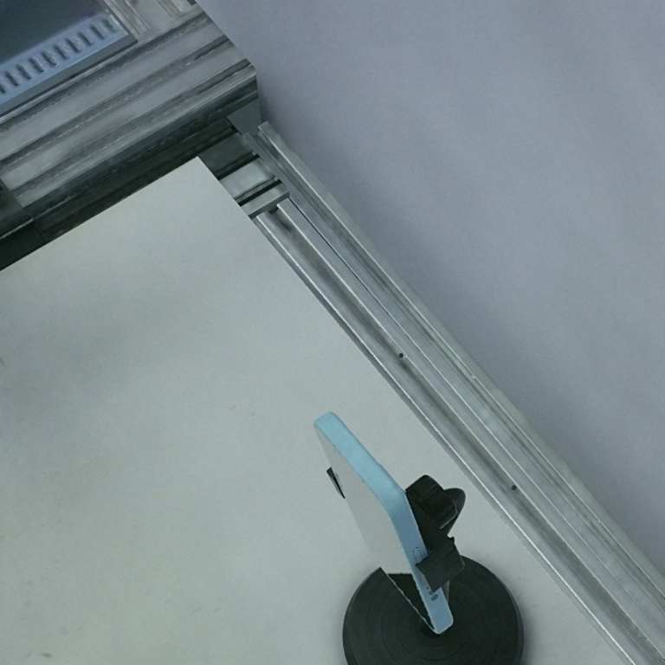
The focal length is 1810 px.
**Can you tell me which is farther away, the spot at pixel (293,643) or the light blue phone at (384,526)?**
The spot at pixel (293,643).

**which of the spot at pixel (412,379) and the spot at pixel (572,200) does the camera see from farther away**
The spot at pixel (412,379).

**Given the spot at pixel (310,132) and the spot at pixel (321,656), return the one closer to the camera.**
The spot at pixel (321,656).

